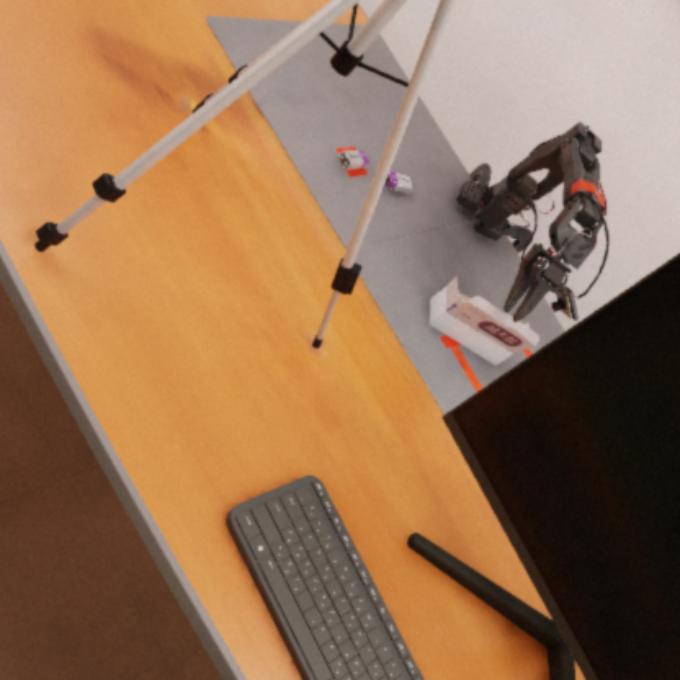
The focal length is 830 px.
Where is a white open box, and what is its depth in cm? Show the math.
Location: (476, 331)
Opposite edges: (434, 295), (522, 351)
Apparent span = √((522 - 434)² + (351 - 295)²) = 104 px
Physical span ≈ 15.1 cm
Distance from the camera = focal length × physical span / apparent span = 830 × 15.1 / 104 = 120.5 cm
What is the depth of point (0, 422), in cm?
150.4
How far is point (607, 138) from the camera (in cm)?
145.5
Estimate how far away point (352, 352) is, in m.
1.067
